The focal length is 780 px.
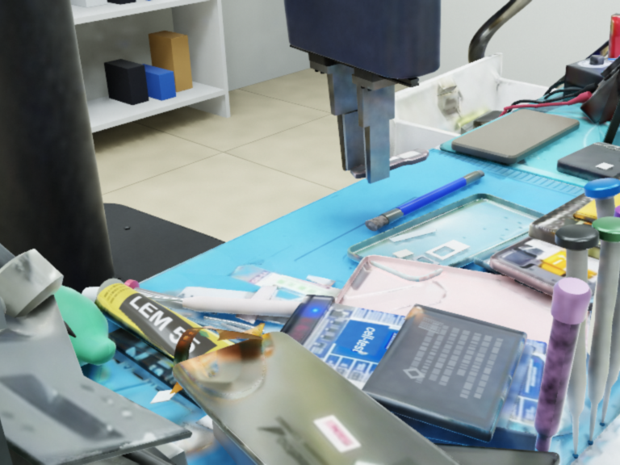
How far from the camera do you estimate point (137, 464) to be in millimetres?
307

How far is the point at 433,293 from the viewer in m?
0.513

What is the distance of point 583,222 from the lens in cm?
55.2

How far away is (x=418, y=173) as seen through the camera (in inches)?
28.23

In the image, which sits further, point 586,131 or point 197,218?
point 197,218

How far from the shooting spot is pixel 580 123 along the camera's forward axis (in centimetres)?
82.8

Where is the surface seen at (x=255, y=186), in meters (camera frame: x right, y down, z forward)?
(-0.179, -0.153, 2.578)

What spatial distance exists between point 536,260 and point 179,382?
0.262m

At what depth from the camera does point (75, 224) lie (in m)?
1.032

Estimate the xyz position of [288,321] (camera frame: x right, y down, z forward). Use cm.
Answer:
(-1.3, 5.3, 46.4)

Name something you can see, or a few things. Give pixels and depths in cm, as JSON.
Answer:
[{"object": "black battery", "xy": [461, 362], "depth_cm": 40.9}, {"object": "phone", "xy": [518, 144], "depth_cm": 74.8}]

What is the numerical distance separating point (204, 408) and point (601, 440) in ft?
0.659

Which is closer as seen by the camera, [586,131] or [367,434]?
[367,434]

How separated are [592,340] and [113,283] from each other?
0.979ft

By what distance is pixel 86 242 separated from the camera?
105.4cm

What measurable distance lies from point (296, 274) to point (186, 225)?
1.805 m

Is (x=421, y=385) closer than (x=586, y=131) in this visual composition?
Yes

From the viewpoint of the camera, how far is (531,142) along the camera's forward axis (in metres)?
0.751
